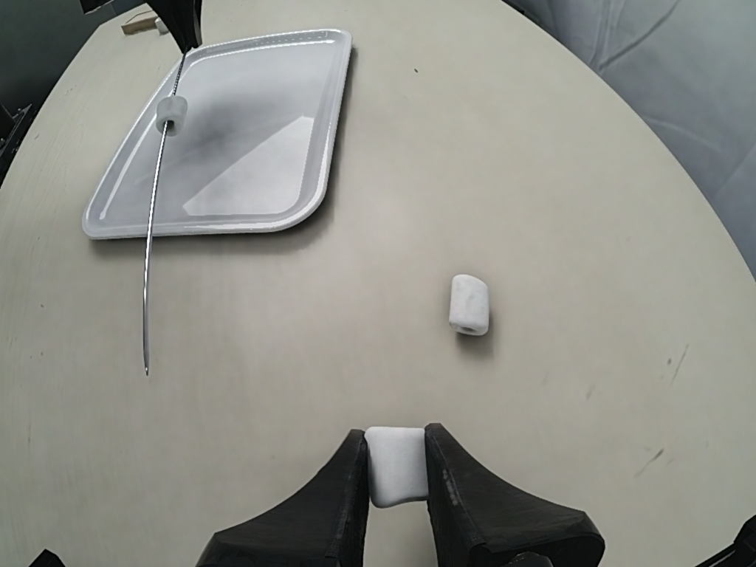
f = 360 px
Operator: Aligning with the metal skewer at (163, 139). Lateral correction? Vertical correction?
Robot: 12.9 centimeters left, 12.5 centimeters up.
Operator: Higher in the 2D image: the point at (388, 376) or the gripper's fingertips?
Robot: The point at (388, 376).
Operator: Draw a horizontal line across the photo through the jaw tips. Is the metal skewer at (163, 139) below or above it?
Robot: Above.
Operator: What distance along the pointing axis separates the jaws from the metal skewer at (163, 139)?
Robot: 8.0 centimeters.
